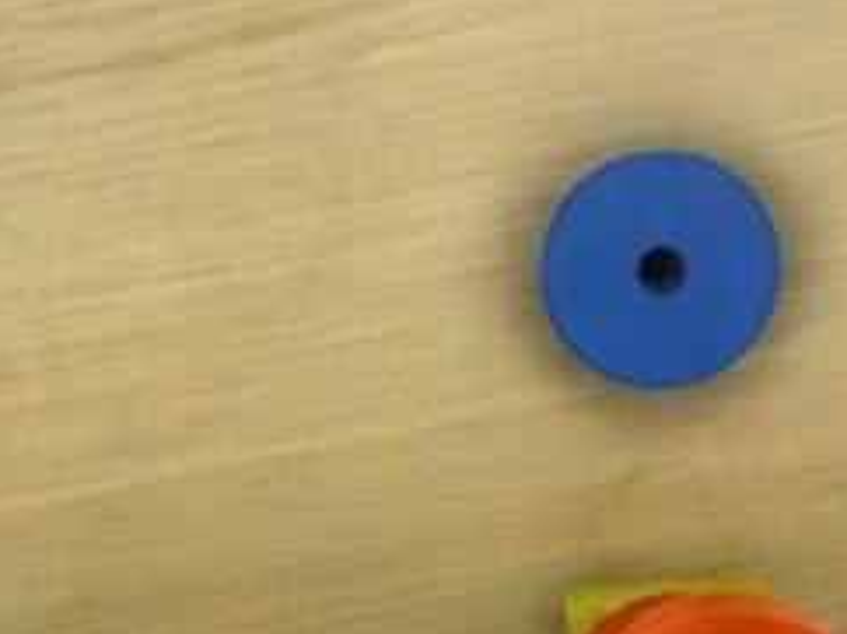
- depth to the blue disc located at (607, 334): 8 inches
